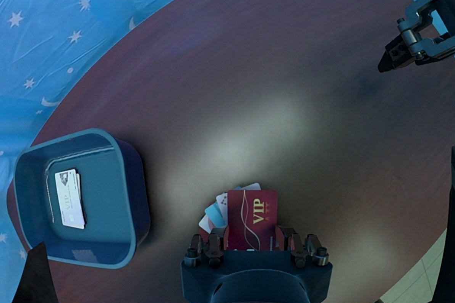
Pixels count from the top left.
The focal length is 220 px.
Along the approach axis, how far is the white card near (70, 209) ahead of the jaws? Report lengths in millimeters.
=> 22 mm
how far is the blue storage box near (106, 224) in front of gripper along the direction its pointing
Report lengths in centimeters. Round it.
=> 3 cm
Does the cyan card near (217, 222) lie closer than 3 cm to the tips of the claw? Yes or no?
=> no
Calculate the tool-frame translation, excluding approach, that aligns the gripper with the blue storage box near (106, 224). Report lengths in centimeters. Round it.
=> 21 cm left; 2 cm down
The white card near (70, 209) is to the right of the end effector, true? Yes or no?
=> no
